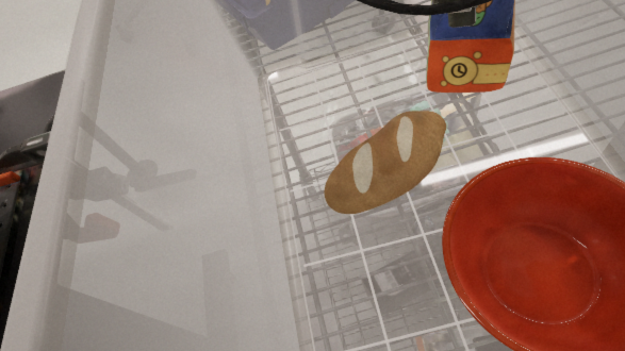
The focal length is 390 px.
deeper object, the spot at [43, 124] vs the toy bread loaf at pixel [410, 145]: spot at [43, 124]
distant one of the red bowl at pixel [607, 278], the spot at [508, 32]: spot at [508, 32]
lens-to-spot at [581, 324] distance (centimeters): 29
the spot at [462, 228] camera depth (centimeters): 32
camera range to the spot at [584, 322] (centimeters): 29
